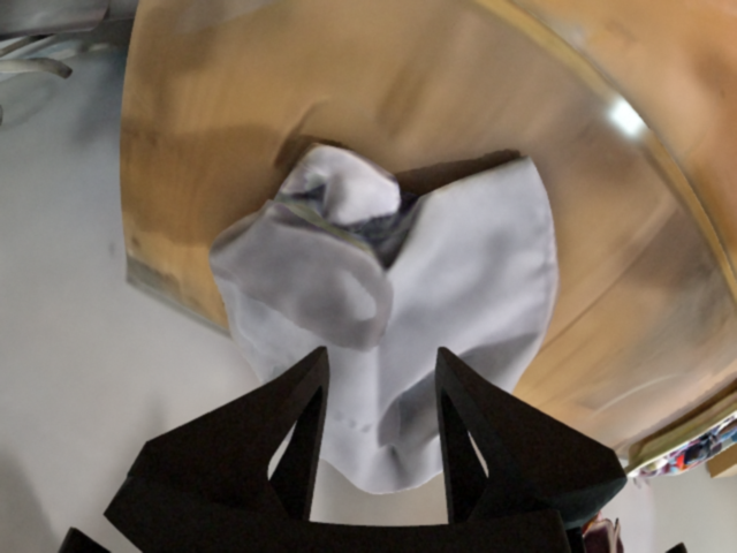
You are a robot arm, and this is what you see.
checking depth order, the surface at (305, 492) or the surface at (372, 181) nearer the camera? the surface at (305, 492)
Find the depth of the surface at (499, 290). roughly 5.6 inches
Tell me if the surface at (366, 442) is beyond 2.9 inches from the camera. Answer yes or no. yes
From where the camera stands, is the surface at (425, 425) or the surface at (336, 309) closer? the surface at (336, 309)
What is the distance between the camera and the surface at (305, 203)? roughly 6.0 inches
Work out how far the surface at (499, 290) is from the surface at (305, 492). roughly 4.6 inches
